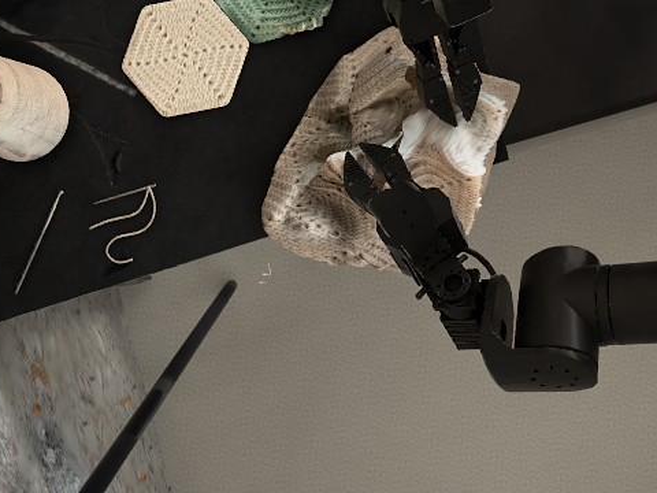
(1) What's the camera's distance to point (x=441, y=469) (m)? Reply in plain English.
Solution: About 1.97 m.
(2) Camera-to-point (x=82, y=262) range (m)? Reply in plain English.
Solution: 1.26 m from the camera.
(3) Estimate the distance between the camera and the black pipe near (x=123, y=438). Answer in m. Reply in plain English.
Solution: The depth is 1.21 m.
